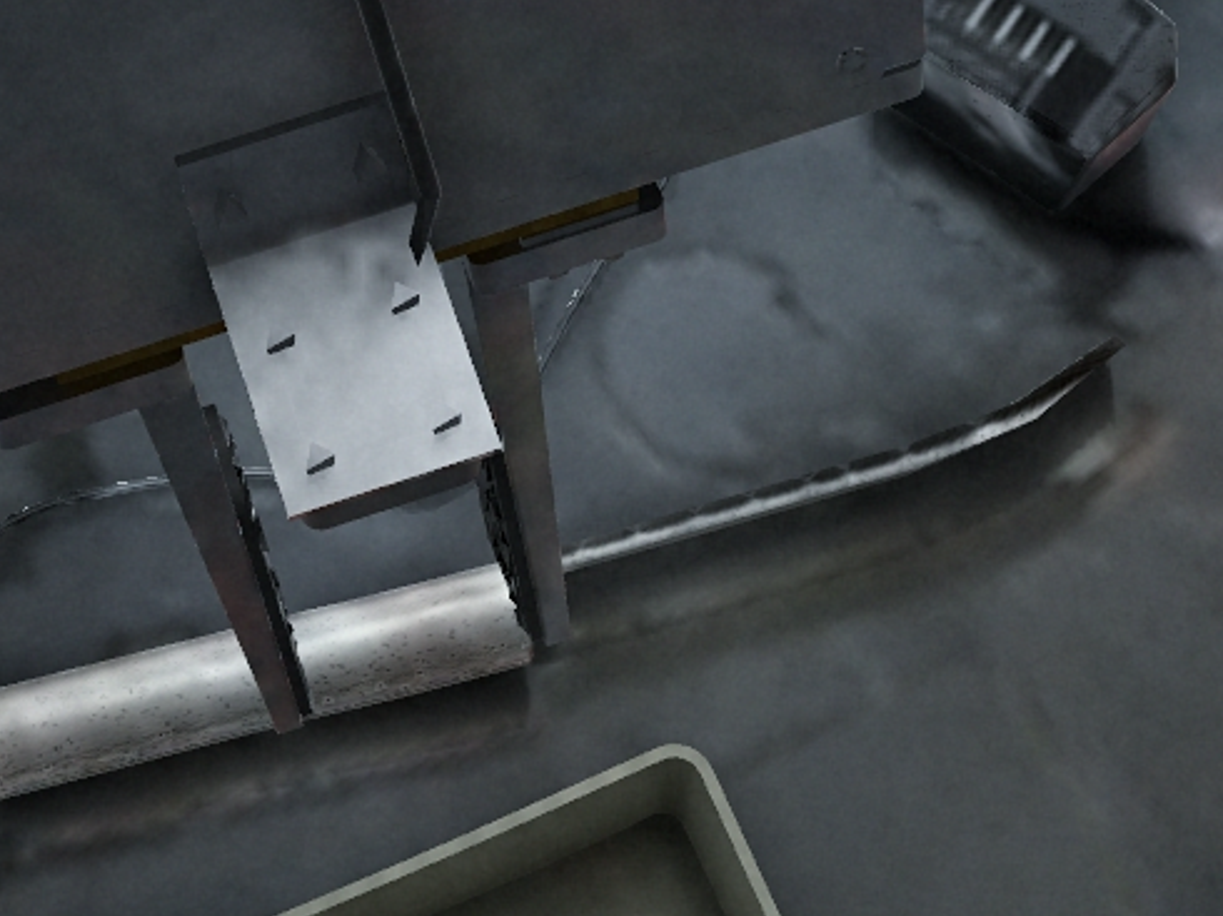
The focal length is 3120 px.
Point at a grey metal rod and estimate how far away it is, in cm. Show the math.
Pixel: (16, 735)
Edges: (91, 664), (118, 768)
Apparent size = sqrt((118 - 91)**2 + (768 - 664)**2) = 107 px
Real size ~ 2.2 cm
Distance = focal length * real size / apparent size = 3120 * 2.2 / 107 = 64.1 cm
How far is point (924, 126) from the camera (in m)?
0.702
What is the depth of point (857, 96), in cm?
39.9
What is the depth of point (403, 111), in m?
0.368
